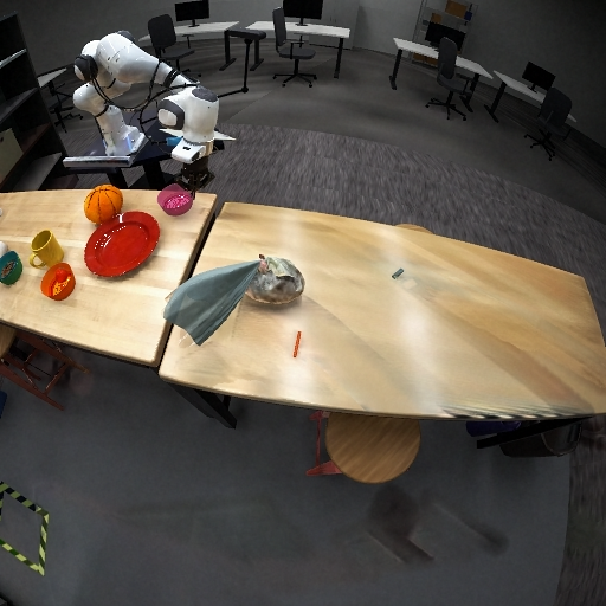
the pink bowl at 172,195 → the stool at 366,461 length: 106 centimeters
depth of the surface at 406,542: 122 centimeters
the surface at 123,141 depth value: 109 centimeters
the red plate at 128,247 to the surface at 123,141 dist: 66 centimeters
